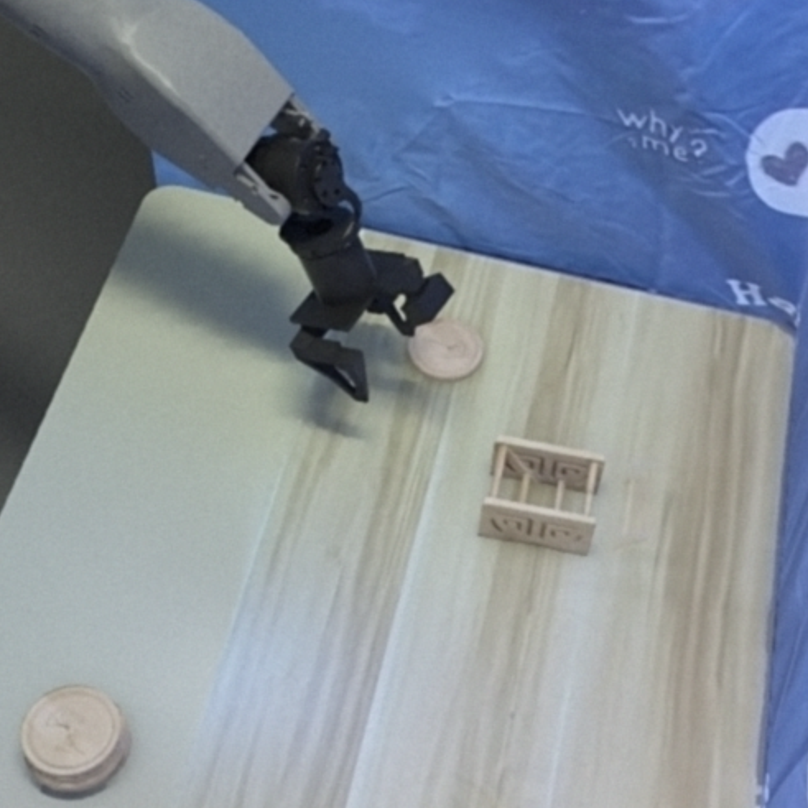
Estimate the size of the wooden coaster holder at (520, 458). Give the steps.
Real span ≈ 9.7 cm
Edge pixels: (490, 485), (592, 504)
Apparent span = sqrt((592 - 490)^2 + (504 - 485)^2) = 104 px
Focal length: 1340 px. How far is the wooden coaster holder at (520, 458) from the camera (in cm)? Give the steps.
Distance = focal length * real span / apparent span = 1340 * 9.7 / 104 = 125.0 cm
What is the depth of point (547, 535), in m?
1.275
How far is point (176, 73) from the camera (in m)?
1.029
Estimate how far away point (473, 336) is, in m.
1.402
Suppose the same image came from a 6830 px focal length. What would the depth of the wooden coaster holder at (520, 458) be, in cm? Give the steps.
Distance = focal length * real span / apparent span = 6830 * 9.7 / 104 = 637.0 cm
